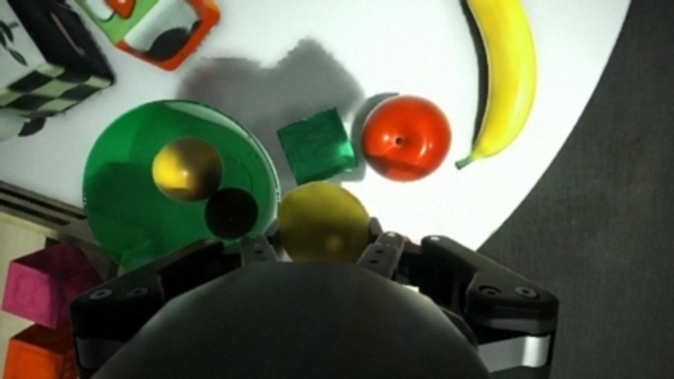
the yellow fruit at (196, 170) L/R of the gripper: Left.
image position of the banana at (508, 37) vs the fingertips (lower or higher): Higher.
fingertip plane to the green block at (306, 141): 7.2 cm.
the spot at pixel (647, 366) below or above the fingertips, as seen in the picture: Below.
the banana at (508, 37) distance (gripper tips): 21.9 cm.
